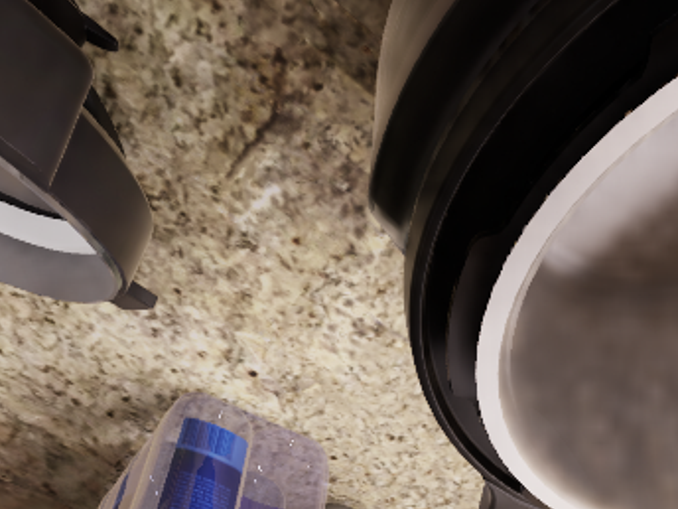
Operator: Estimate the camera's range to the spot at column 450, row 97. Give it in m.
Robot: 0.180 metres.
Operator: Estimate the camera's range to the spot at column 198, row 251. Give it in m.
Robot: 0.431 metres.
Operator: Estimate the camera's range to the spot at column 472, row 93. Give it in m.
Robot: 0.173 metres.
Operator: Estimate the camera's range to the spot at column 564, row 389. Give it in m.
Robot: 0.256 metres.
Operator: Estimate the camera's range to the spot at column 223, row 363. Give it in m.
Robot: 0.486 metres.
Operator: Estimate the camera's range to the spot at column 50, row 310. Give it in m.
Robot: 0.467 metres.
